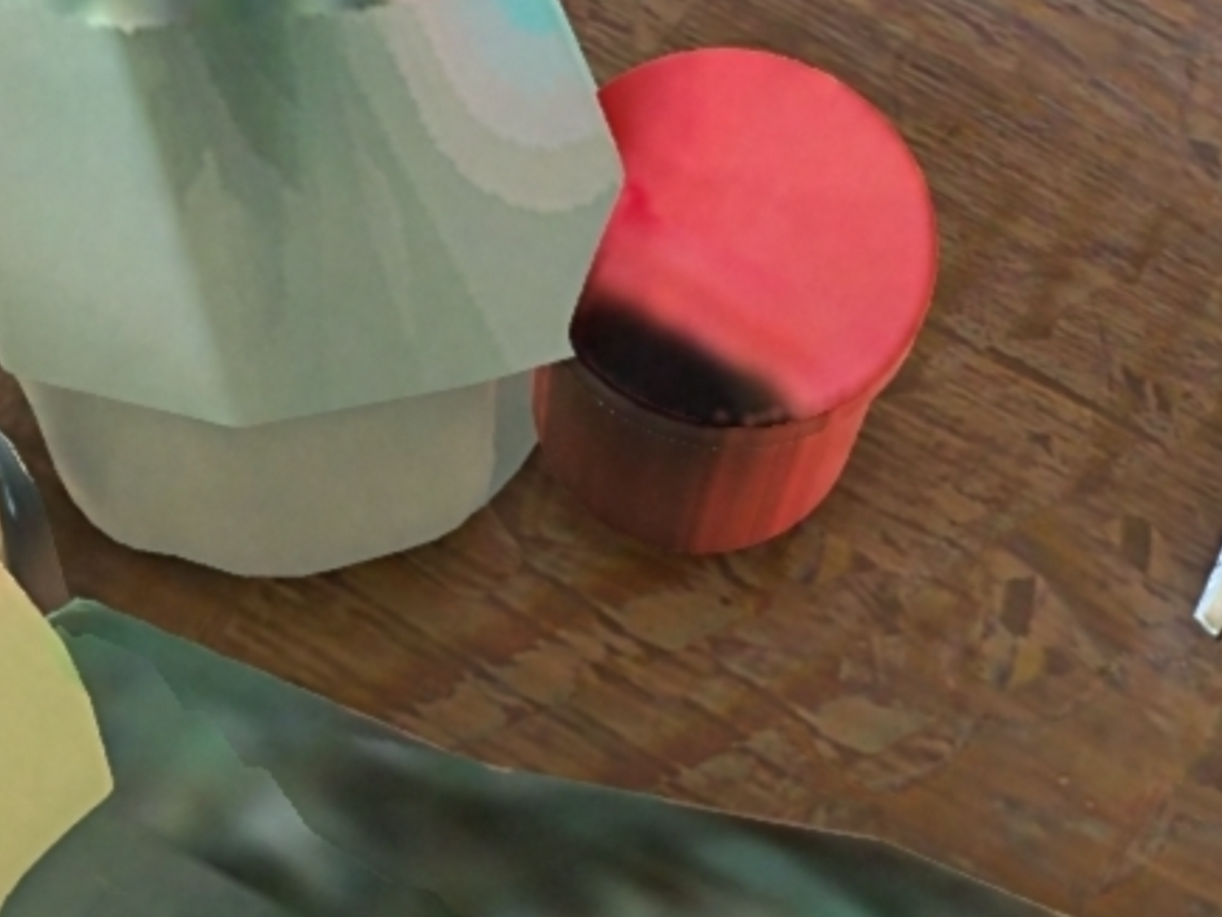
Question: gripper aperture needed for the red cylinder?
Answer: 53 millimeters wide.

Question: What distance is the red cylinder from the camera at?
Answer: The camera is 509 millimeters from the red cylinder.

